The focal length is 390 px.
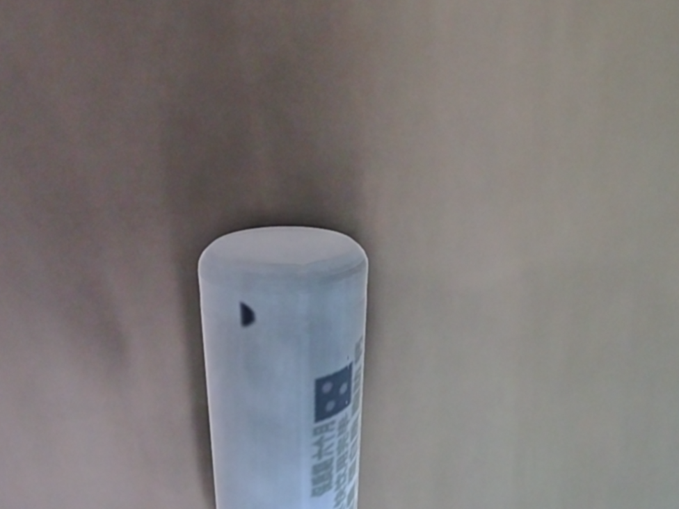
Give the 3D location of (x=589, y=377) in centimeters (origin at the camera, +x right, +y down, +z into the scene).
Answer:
(10.2, 5.0, 17.3)

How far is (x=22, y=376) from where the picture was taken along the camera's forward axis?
5.73 inches

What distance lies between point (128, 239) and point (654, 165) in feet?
0.629

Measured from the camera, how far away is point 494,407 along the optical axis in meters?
0.173

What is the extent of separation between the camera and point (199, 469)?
0.166 meters

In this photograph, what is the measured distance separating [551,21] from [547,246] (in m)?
0.078

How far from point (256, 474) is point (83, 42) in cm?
14.1

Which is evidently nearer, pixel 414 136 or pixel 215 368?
pixel 215 368

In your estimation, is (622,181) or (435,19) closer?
(435,19)

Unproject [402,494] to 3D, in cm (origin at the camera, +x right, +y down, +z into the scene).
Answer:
(2.7, 10.5, 18.1)

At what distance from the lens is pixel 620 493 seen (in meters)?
0.193

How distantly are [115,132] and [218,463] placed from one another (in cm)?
11.1

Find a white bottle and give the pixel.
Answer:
(274, 318)

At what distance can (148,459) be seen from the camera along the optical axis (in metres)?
0.162

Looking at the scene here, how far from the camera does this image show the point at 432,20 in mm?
126

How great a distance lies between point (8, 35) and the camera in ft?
0.369

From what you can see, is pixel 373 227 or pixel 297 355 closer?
pixel 297 355

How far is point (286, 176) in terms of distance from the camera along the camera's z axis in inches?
5.32
